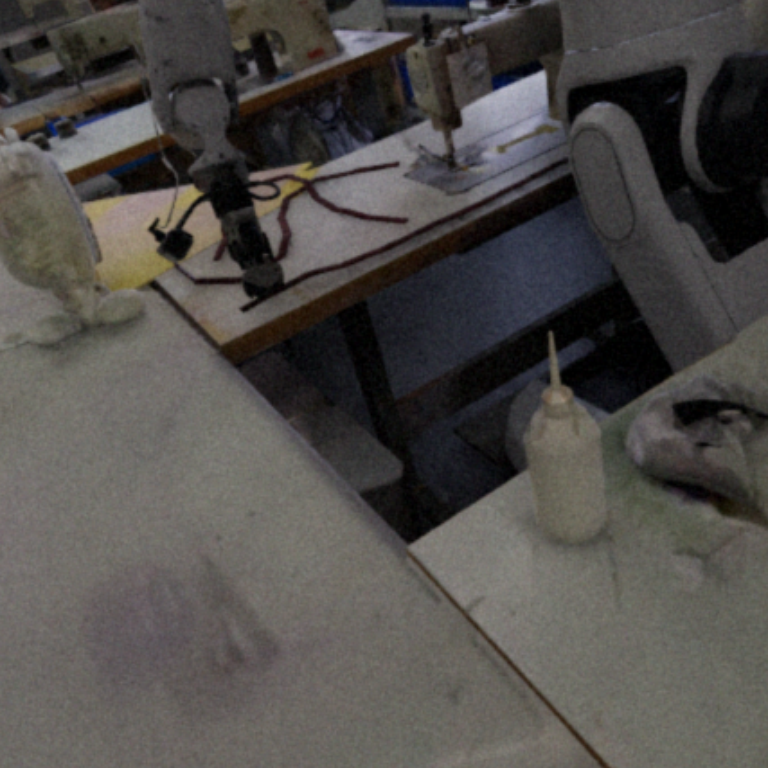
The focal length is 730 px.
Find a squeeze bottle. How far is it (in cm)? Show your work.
Pixel: (558, 481)
Opposite edges: (523, 440), (600, 434)
Apparent span = sqrt((600 - 523)**2 + (440 - 434)**2) = 77 px
Real span ~ 6.1 cm
Depth = focal length * real span / apparent span = 730 * 6.1 / 77 = 57.8 cm
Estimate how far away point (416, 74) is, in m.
1.25
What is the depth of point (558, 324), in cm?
179.0
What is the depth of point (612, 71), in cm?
92.4
